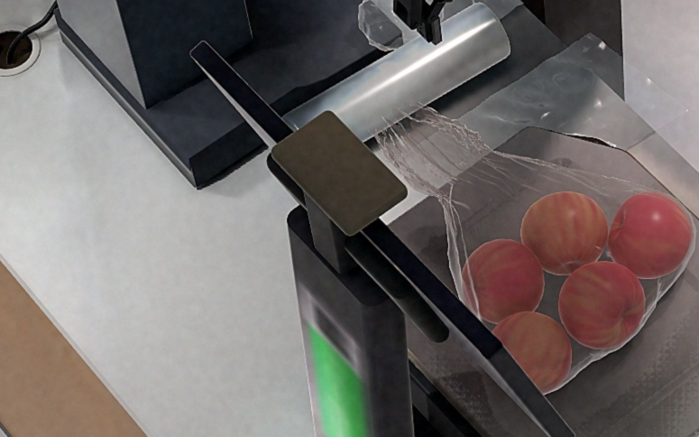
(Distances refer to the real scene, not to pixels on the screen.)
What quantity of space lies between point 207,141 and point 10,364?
550 mm

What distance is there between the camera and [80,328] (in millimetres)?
2906

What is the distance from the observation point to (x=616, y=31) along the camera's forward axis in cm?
356.1

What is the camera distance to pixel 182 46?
2.938 m

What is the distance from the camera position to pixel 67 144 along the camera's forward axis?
3031 mm

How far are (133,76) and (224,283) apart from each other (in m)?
0.227

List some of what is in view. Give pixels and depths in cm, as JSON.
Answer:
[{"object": "black checkout machine", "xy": [335, 191], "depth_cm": 226.5}]

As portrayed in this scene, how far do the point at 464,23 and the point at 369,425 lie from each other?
620 millimetres

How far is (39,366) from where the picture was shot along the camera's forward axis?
3201 mm

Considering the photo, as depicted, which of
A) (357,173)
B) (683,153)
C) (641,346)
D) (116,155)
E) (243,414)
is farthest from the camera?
(683,153)

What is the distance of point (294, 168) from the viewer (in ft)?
7.484

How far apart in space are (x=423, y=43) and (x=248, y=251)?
0.277m

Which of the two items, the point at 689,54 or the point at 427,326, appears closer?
the point at 427,326

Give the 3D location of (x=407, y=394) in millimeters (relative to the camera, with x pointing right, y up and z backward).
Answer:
(49, -148, -2469)

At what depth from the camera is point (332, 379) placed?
8.259ft

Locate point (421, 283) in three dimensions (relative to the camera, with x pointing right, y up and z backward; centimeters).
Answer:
(5.5, -4.9, -224.5)

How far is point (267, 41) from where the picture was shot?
3.018 metres

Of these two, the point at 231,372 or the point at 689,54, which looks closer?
the point at 231,372
